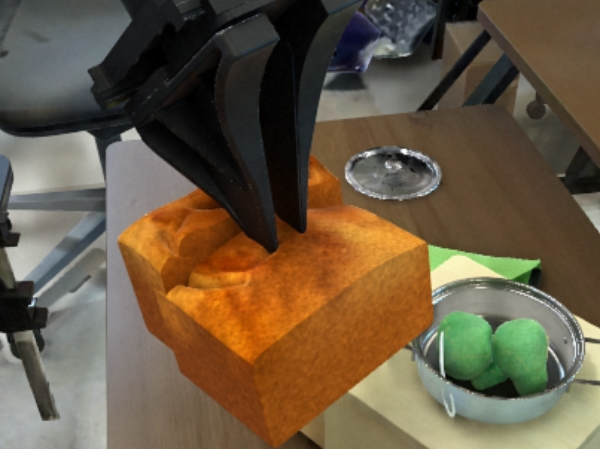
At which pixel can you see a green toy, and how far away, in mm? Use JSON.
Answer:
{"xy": [483, 362], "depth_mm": 477}

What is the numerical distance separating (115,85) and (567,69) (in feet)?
1.76

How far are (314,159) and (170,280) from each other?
0.10 metres

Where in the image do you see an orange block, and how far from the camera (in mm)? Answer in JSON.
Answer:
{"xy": [261, 367], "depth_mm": 343}

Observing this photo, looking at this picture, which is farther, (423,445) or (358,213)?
(423,445)

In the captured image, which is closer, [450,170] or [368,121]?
[450,170]

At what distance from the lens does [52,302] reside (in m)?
1.80

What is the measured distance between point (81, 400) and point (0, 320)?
0.84 meters

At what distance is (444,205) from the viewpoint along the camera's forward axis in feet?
2.70

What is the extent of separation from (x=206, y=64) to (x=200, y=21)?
1.7 cm

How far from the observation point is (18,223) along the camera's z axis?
202.7cm

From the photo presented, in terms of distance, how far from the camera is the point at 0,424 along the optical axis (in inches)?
60.88

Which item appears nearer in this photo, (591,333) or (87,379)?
(591,333)

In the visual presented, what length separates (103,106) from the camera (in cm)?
35.3

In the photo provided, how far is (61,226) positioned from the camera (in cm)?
201.2

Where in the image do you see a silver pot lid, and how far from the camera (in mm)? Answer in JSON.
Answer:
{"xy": [383, 174], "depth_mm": 863}

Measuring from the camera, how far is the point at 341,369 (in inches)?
14.95

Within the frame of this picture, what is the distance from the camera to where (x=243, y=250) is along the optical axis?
0.38m

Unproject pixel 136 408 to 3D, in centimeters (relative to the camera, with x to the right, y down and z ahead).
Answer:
(-11.9, 13.4, 63.0)

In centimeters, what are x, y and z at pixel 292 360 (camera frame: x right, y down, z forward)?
(-0.3, 5.6, 35.5)
